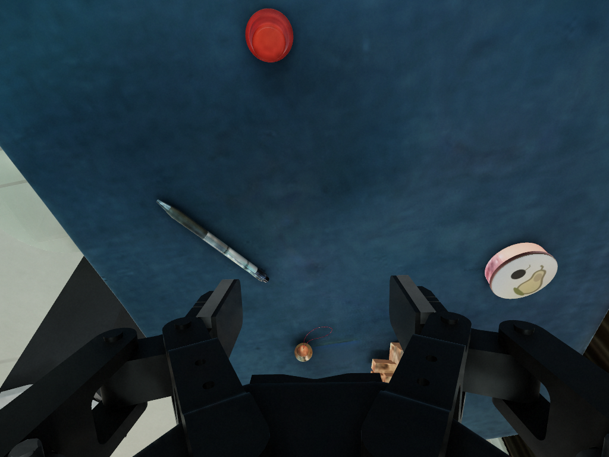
Operator: Find the left/right offset of the small red tapered cylinder relative to the tips of the gripper.
Robot: 0.028 m left
Operator: distance left right from fingers to the spot at (x=551, y=231)?
Robot: 0.258 m right
Operator: Before grasping the spot at (x=336, y=152), what lateral and vertical alignment move is needed?
Robot: 0.019 m right; 0.058 m up
Operator: Euclidean distance, fingertips → the spot at (x=103, y=270)?
Robot: 0.315 m
Operator: How far must the end effector move forward until its tips are level with the spot at (x=551, y=231)?
Robot: 0.239 m
Operator: Compute the depth of the small red tapered cylinder in camera coordinates.
Robot: 0.231 m
Operator: From the tips of the fingers, how far forward along the approach axis is the spot at (x=336, y=152)?
Robot: 0.177 m
